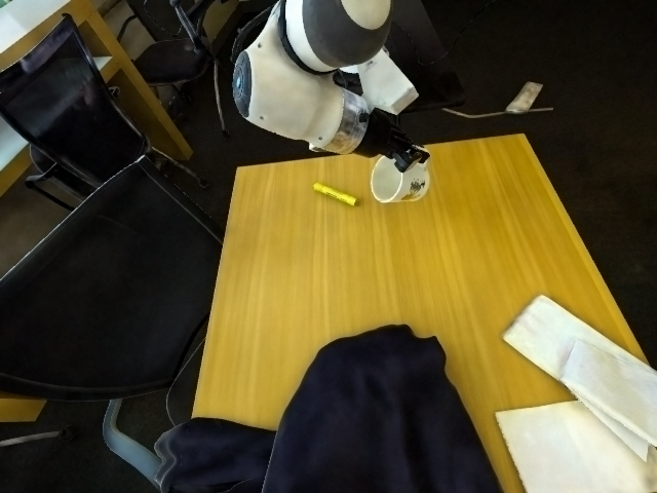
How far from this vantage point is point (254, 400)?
51.3cm

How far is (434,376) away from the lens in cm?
43.4

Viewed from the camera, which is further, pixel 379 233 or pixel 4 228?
pixel 4 228

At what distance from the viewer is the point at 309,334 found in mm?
558

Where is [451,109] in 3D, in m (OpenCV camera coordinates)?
(0.803, -0.897, 1.901)

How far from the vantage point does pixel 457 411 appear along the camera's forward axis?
0.43m

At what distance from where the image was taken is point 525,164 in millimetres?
690

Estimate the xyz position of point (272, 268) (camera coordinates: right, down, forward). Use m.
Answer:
(-0.123, 0.049, 0.640)

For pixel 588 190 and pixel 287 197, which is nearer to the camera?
pixel 287 197

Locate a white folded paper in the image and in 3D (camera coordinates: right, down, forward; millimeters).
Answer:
(546,342), at (367, 161, 488)

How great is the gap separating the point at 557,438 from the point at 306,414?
37.2 cm

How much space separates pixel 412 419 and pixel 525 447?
0.566ft

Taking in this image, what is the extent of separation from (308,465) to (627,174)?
2.02m

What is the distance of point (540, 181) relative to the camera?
2.171 feet

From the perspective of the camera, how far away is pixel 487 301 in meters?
0.55

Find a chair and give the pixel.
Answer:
(71,134)

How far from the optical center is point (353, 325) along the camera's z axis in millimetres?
556

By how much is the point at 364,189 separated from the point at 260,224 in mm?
270

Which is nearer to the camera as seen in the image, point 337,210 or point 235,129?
point 337,210
